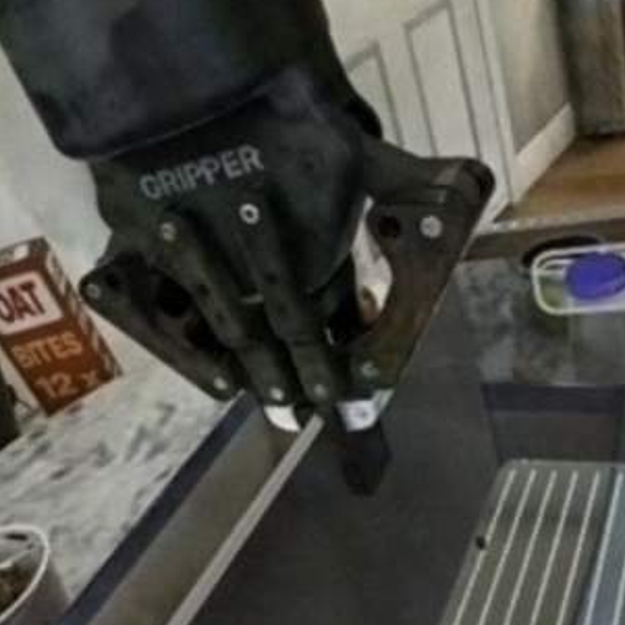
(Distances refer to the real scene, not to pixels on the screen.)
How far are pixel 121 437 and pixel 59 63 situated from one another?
0.693 m

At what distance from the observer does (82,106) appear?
0.171 metres

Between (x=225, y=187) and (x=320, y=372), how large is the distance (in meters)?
0.056

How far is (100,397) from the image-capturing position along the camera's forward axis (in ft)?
3.004

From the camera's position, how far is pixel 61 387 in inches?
40.04

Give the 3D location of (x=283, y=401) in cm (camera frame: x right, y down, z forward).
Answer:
(-0.9, 2.7, 23.0)

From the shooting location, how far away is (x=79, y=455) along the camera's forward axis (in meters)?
0.810

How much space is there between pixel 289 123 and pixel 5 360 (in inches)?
53.13

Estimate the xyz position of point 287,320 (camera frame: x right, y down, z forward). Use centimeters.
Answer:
(-0.7, 0.3, 20.7)

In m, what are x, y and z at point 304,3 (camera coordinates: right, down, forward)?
(-0.002, -0.066, 0.179)

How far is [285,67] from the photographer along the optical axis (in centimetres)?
17.5

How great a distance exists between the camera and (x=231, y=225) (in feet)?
0.673

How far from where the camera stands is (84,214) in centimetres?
153.2

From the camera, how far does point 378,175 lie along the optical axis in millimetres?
188

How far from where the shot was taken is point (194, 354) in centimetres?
23.5
